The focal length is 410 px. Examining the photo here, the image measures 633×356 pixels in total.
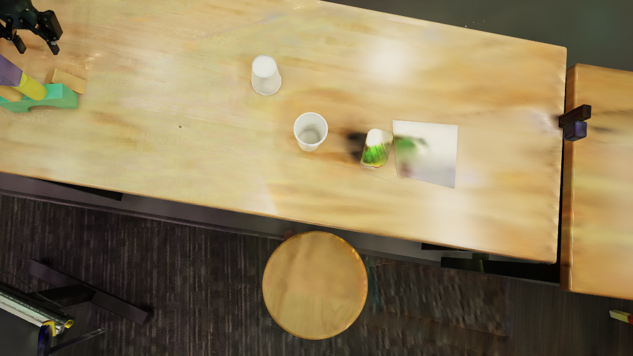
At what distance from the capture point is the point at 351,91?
3.512ft

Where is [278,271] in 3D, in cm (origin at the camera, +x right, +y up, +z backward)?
(-11.7, -28.7, -127.2)

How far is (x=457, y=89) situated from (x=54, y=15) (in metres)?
0.960

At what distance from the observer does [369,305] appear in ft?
6.248

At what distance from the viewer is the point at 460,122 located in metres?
1.075

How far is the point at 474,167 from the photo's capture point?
1.057m

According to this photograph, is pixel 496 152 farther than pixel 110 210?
No

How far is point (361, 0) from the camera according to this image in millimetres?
2160

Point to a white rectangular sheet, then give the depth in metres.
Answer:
(432, 158), 1.052 metres

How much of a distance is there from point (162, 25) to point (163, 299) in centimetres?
125.9

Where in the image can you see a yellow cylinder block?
(25, 86)

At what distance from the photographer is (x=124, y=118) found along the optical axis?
1.022 m

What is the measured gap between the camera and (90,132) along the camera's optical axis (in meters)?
1.011

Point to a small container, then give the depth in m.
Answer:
(382, 138), 0.963 m

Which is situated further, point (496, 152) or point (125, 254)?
point (125, 254)

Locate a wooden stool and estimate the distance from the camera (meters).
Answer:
(326, 300), 1.267 meters

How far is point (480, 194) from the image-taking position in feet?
3.433

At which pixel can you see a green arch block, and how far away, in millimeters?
(65,97), 959 millimeters

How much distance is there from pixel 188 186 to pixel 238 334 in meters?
1.084

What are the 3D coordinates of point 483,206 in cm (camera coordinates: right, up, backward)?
(42.1, -7.1, -104.2)

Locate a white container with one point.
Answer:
[311, 132]

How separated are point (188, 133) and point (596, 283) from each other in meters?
1.084

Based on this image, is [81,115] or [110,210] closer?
[81,115]
